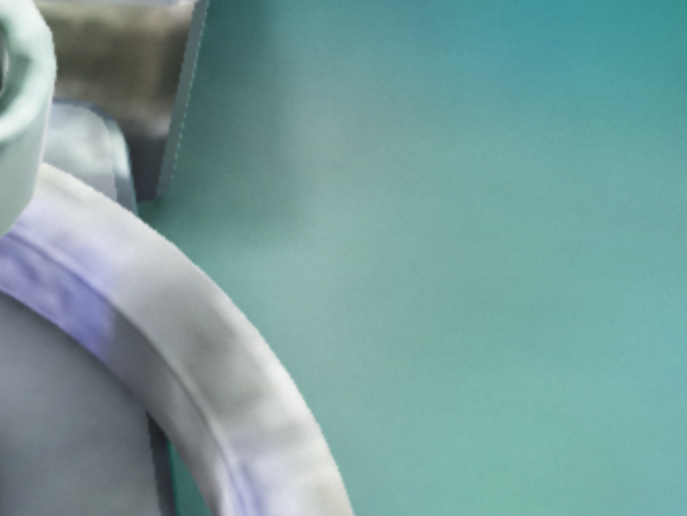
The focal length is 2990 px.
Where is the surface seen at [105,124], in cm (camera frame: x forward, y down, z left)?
(25.3, -1.1, 2.0)

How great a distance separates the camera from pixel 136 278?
0.760 feet

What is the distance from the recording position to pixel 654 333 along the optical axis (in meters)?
0.27

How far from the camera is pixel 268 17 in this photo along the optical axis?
11.48 inches

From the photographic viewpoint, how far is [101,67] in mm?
256

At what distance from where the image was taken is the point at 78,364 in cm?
23.6

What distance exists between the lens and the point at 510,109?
289 mm

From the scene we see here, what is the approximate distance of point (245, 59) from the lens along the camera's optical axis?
0.29 meters

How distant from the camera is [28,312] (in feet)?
0.78

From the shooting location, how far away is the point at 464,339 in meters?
0.27
